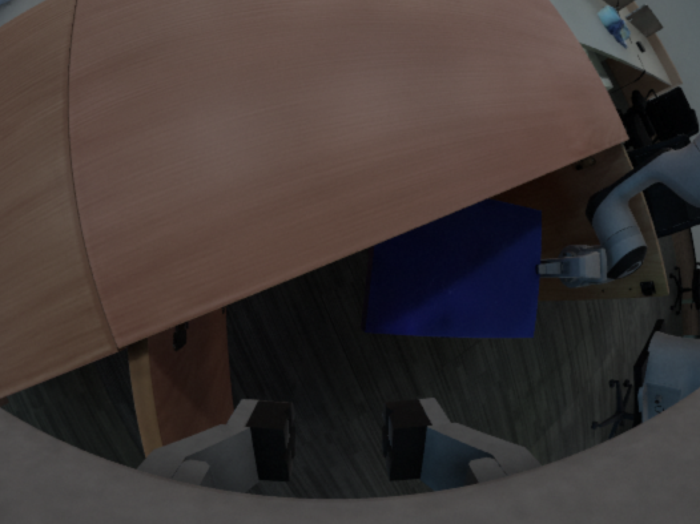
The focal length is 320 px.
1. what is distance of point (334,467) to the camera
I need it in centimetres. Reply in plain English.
In this image, the depth of point (334,467) is roughly 106.7 centimetres.
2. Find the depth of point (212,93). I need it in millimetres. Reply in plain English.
The estimated depth of point (212,93) from the camera is 208 millimetres.
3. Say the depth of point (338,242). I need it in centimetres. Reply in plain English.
Point (338,242) sits 22.9 centimetres from the camera.
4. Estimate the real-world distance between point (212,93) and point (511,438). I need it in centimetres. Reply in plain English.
A string stretched from point (212,93) to point (511,438) would measure 186.2 centimetres.
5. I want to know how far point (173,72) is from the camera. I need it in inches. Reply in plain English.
Along the camera's viewing axis, point (173,72) is 7.8 inches out.
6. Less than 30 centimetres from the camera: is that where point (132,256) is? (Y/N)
Y
